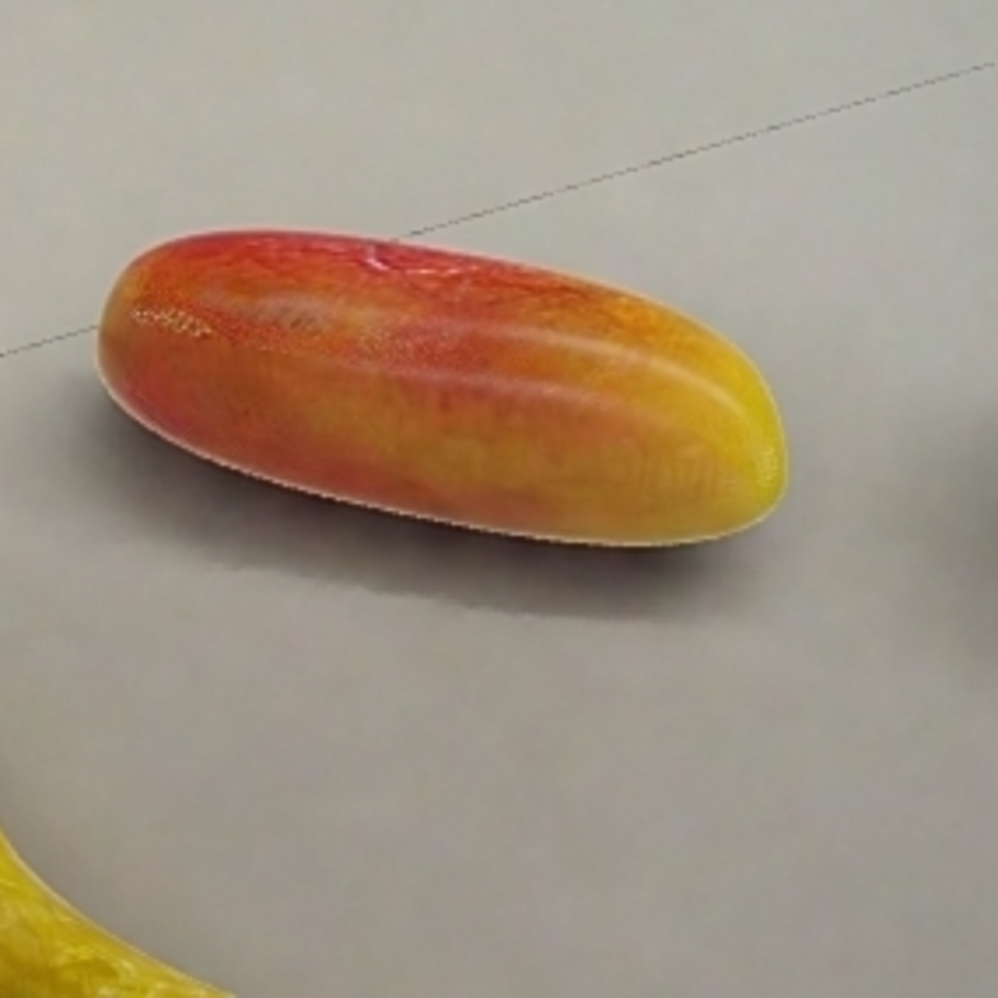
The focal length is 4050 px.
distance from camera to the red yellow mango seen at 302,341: 667 millimetres.
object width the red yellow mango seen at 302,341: 45 millimetres.
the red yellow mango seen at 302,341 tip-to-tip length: 116 millimetres.
